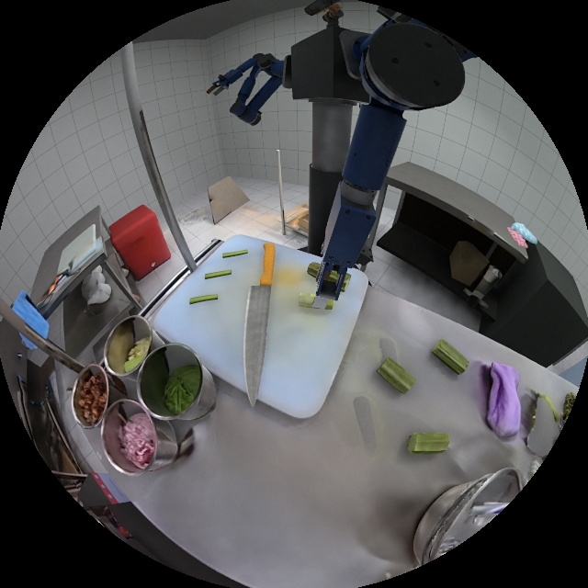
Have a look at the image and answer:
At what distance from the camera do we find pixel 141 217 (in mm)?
1442

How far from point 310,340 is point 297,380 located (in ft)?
0.25

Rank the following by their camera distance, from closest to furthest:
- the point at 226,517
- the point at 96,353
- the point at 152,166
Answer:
the point at 226,517
the point at 152,166
the point at 96,353

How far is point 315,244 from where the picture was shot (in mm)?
922

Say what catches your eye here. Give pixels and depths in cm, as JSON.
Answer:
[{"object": "white cutting board", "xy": [310, 361], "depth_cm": 33.2}, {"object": "steel container", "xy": [135, 332], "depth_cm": 34.9}, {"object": "green gourd segment", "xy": [414, 444], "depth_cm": 22.9}]

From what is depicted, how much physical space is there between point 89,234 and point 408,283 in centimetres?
231.0

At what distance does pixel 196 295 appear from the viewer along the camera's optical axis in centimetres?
42.6

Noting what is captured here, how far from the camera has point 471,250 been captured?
48.41 inches

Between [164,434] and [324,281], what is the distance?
349 mm

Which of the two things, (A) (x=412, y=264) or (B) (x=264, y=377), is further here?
(A) (x=412, y=264)

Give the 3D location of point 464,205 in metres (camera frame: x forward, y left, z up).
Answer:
(0.812, -0.960, 0.499)

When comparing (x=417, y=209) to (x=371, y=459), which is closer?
(x=371, y=459)

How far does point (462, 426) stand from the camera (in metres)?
0.25

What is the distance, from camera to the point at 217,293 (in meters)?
0.43

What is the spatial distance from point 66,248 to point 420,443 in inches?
68.21

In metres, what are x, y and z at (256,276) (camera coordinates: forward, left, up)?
(0.456, 0.083, 0.040)

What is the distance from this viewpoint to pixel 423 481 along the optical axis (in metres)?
0.20

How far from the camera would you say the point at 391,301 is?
44.1cm
